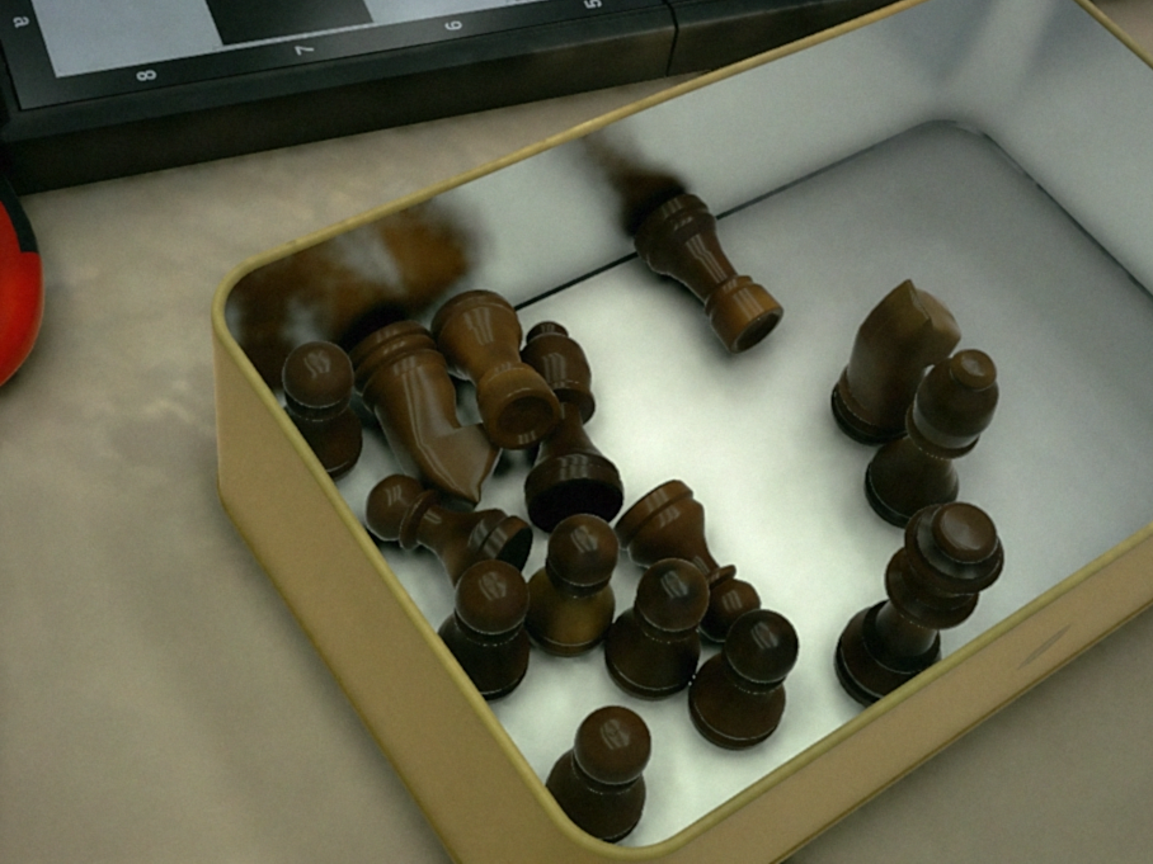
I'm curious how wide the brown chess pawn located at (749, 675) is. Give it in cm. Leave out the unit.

1.4

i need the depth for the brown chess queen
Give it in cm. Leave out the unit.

25.7

